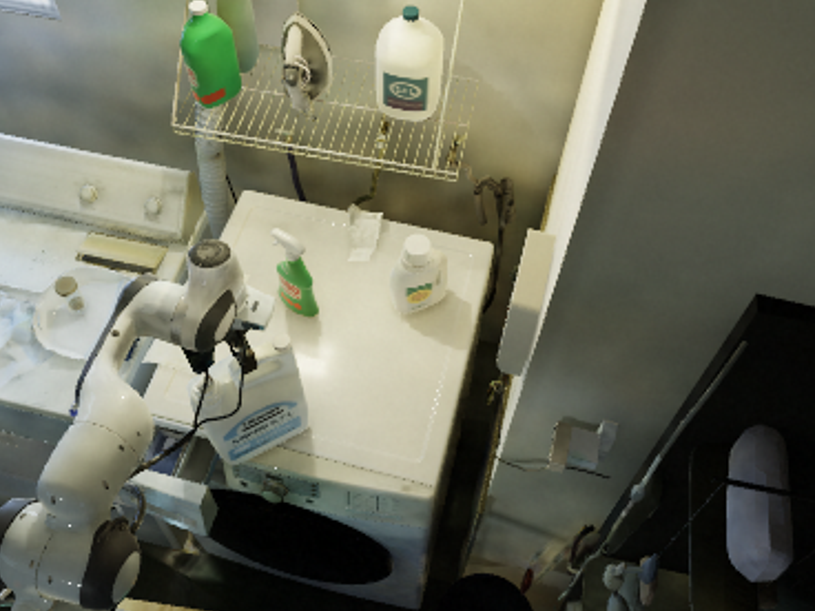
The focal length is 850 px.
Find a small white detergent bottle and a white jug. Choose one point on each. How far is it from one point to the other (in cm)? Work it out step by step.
Small white detergent bottle: at (428, 284), depth ≈ 197.3 cm
White jug: at (408, 71), depth ≈ 190.6 cm
Offset in the image plane ≈ 48.4 cm
Depth offset = 197.3 − 190.6 = 6.7 cm
Total distance = √(offset in the image plane² + depth offset²) = √(48.4² + 6.7²) = 48.9 cm
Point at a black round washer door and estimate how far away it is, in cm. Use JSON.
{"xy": [273, 536], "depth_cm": 203.1}
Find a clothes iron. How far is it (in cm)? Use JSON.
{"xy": [302, 87], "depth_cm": 196.3}
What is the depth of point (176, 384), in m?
1.922
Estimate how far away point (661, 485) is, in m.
1.410
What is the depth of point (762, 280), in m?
1.012
